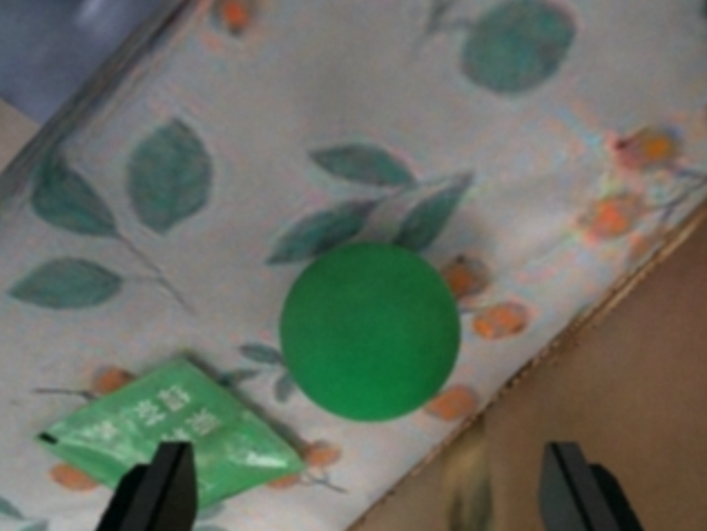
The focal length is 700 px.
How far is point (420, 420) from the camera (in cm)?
32.6
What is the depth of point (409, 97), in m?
0.22
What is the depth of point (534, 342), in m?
0.29
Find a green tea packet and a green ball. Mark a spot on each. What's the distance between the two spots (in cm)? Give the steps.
Green tea packet: at (244, 462), depth ≈ 33.5 cm
Green ball: at (375, 326), depth ≈ 21.3 cm
Offset in the image plane ≈ 9.4 cm
Depth offset = 33.5 - 21.3 = 12.2 cm
Straight-line distance = √(offset in the image plane² + depth offset²) = √(9.4² + 12.2²) = 15.4 cm
